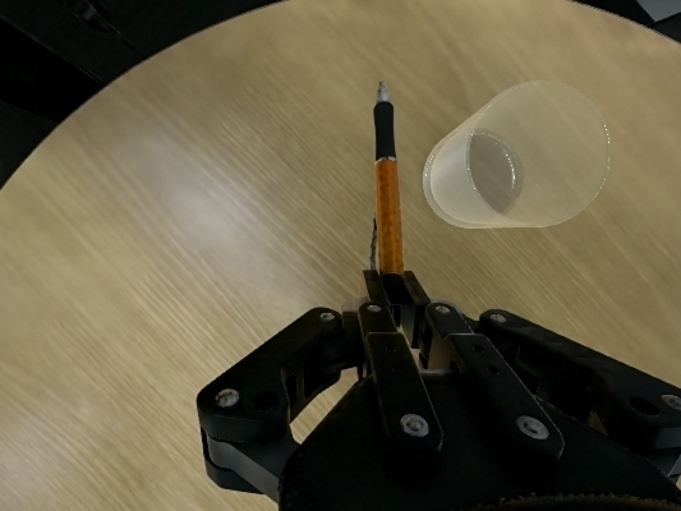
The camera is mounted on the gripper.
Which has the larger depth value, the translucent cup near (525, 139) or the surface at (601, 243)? The surface at (601, 243)
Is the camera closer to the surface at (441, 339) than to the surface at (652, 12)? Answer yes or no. Yes
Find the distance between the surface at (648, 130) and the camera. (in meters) 0.292 m
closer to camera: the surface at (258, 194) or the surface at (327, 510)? The surface at (327, 510)
